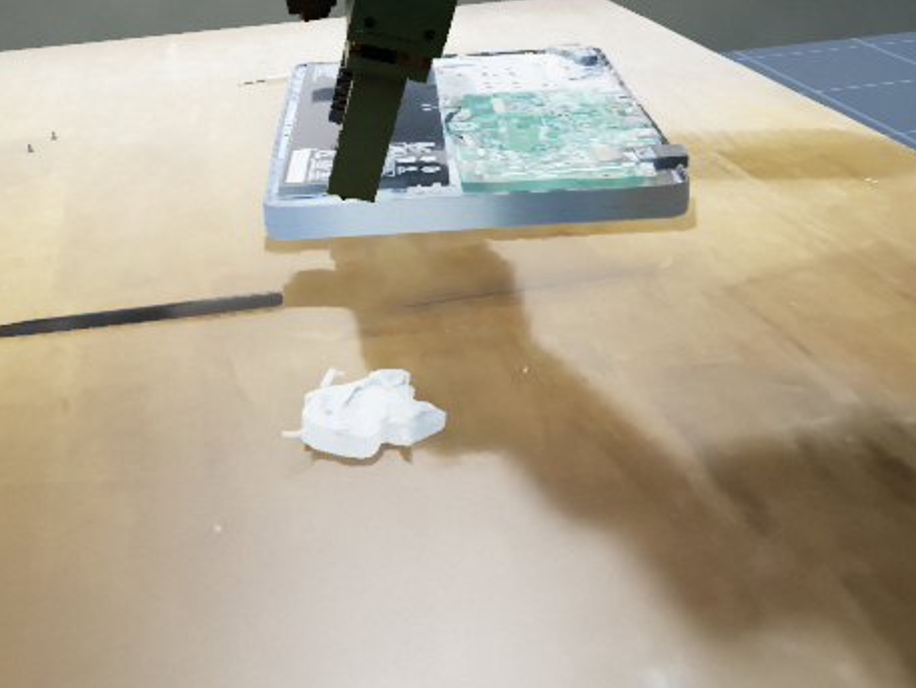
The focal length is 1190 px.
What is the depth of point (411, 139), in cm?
67.3
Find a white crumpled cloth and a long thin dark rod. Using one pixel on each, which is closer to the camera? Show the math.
White crumpled cloth: pixel (367, 416), depth ~ 42.3 cm
Long thin dark rod: pixel (157, 309), depth ~ 52.3 cm
Comparison: 42.3 < 52.3
Answer: white crumpled cloth
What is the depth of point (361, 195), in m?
0.591
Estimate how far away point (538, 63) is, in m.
0.840
